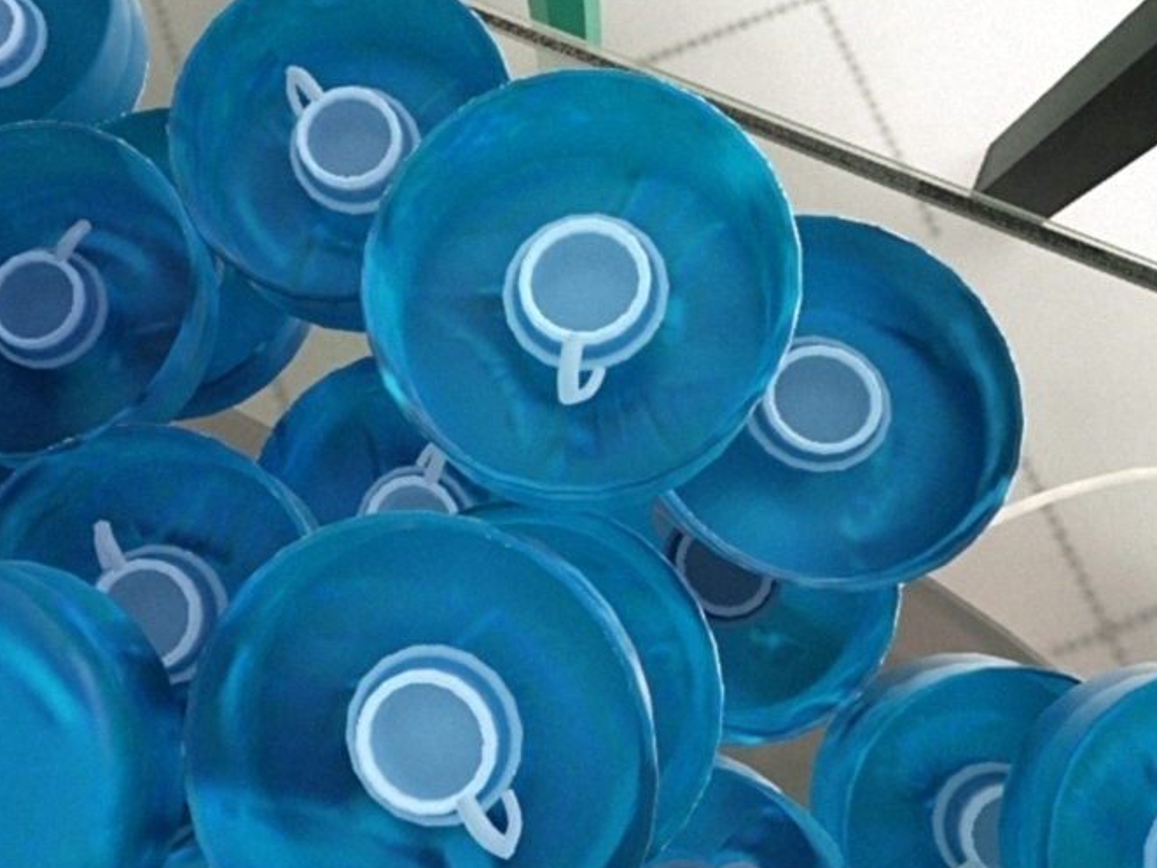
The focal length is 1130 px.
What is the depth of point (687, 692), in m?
0.179
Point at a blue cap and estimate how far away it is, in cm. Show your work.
Pixel: (547, 332)
Edges: (442, 454), (721, 112)
Apparent span = √((721 - 442)² + (454 - 112)²) = 441 px
Physical span ≈ 5.9 cm
Distance from the camera = focal length · physical span / apparent span = 1130 · 5.9 / 441 = 15.1 cm
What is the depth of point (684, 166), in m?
0.168
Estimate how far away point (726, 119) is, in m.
0.151
